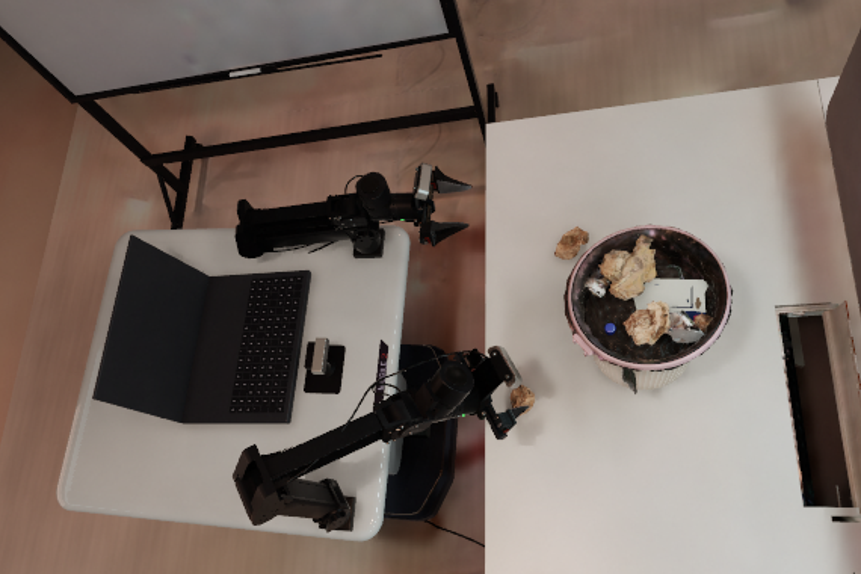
Q: What does the laptop measure across, in centimetres? Answer in JSON.
A: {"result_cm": 39.4}
Q: How far back from the lens is the laptop, in centimetres? Answer in JSON.
A: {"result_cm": 163.0}
Q: I'd like the distance from the camera to the crumpled paper trash near 642,333. Give it in centimetres. Answer in JSON.
A: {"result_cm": 112.7}
